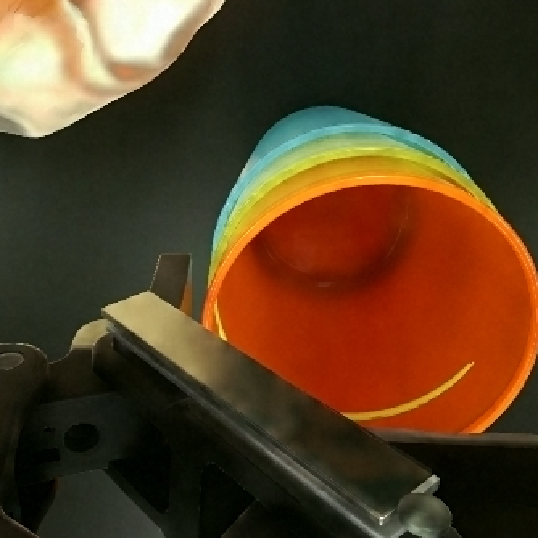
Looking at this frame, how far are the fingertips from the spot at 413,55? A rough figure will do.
12 centimeters.

